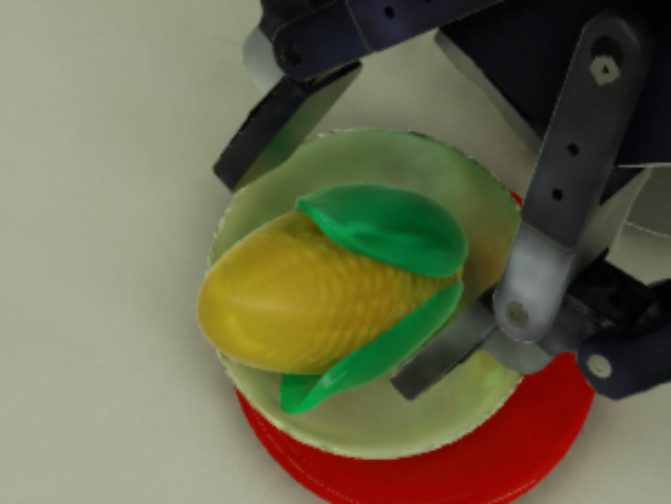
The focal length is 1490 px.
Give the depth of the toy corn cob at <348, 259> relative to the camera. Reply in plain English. The toy corn cob at <348, 259> sits about 343 millimetres away.
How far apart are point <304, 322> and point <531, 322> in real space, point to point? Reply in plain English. That's roughly 67 millimetres.
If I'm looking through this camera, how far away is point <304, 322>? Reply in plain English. Point <304, 322> sits about 336 millimetres away.
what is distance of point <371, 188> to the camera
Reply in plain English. About 355 millimetres.
